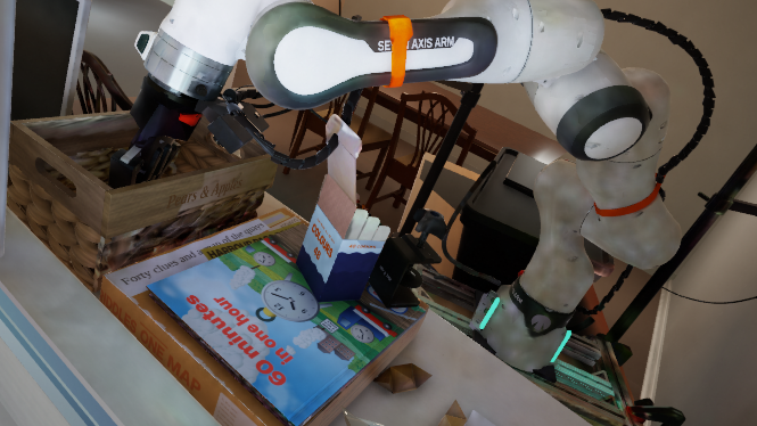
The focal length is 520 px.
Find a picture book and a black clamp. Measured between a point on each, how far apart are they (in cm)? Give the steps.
Picture book: at (284, 328), depth: about 51.7 cm
Black clamp: at (410, 248), depth: about 59.7 cm
Difference across the image: about 15.7 cm
Depth difference = 59.7 - 51.7 = 8.0 cm
Distance = sqrt(difference across the image^2 + depth difference^2) = sqrt(15.7^2 + 8.0^2) = 17.6 cm
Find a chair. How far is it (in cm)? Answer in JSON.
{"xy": [99, 72], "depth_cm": 159.1}
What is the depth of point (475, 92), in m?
1.172
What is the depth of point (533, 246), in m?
1.115
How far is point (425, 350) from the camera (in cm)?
65.7
